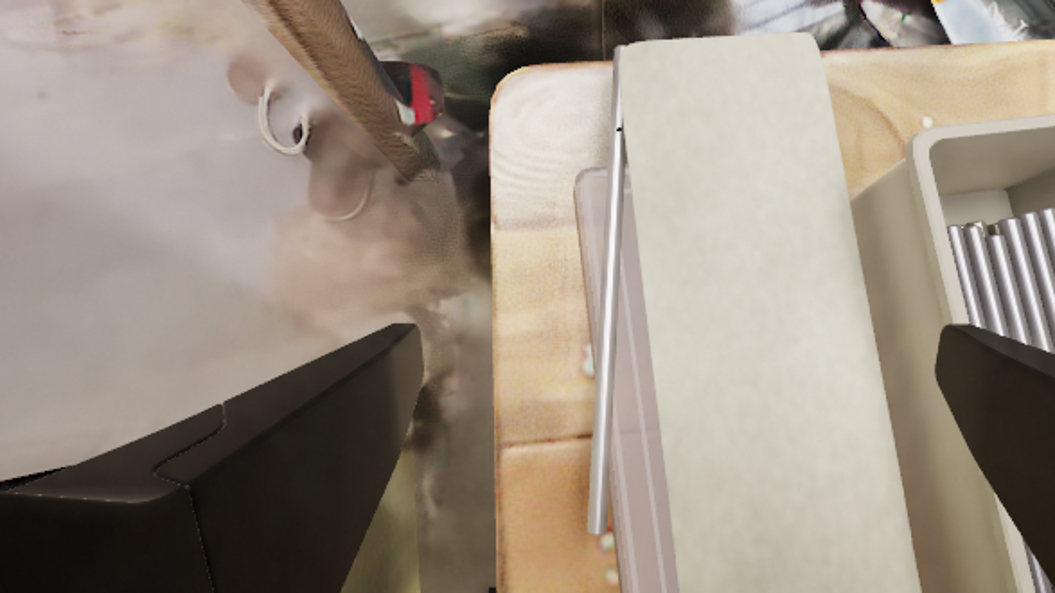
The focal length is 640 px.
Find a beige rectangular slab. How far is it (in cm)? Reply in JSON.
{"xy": [746, 423], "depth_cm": 25.2}
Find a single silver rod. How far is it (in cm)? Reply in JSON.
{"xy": [602, 457], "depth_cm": 25.4}
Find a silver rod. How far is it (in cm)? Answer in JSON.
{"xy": [1050, 227], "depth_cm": 25.2}
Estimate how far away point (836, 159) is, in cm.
27.9
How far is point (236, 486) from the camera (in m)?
0.06
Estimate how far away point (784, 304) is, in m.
0.26
